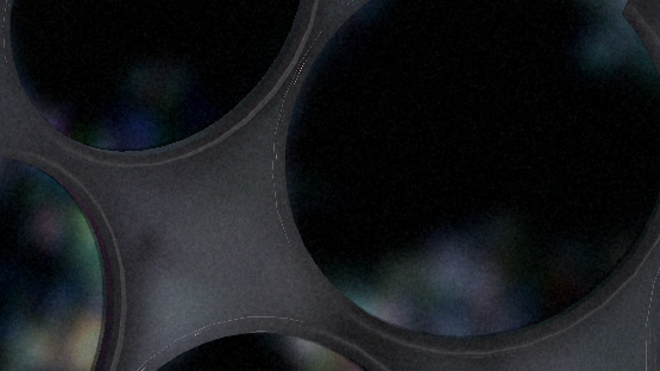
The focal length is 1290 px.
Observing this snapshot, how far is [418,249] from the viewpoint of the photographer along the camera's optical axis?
149mm

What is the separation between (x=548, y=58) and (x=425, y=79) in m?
0.015

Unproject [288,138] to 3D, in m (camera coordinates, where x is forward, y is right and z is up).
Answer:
(0.159, -0.005, 0.006)

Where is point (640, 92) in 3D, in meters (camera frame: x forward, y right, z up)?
(0.144, 0.034, 0.010)

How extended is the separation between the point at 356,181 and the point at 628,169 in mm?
32

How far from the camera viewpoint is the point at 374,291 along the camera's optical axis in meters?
0.150

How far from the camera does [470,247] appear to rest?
0.481 ft

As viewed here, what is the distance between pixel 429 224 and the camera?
0.149 m

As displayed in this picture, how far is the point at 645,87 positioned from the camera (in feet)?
0.472

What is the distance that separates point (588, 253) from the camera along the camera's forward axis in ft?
0.464

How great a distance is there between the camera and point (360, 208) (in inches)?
6.02

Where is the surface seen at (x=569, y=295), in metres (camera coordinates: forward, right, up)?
(0.141, 0.026, -0.012)

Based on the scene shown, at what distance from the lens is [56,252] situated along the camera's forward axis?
168 millimetres

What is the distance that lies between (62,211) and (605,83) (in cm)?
7.2

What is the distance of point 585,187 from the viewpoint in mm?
143
